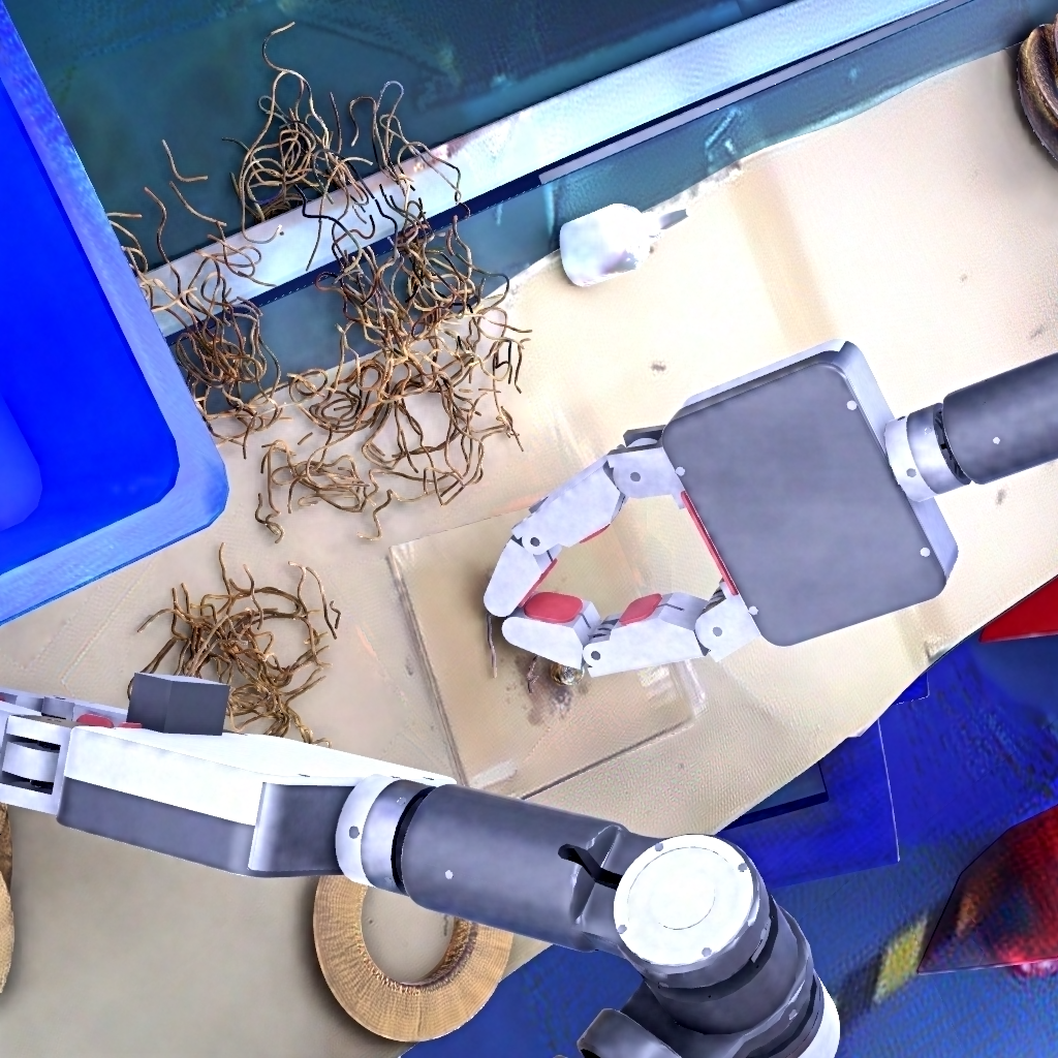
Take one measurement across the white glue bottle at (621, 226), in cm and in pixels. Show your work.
Physical size ≈ 4.2 cm
Opposite edges: (613, 203), (637, 268)
Size in the image = √((637 − 613)² + (268 − 203)²) = 69 px
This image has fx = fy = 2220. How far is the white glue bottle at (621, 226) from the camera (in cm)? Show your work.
Depth = focal length × physical size / size in the image = 2220 × 4.2 / 69 = 135.1 cm
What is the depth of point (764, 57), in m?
1.53
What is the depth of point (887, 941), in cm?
258.5
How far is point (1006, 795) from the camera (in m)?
2.74
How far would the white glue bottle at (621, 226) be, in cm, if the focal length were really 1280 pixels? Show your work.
Depth = focal length × physical size / size in the image = 1280 × 4.2 / 69 = 77.9 cm
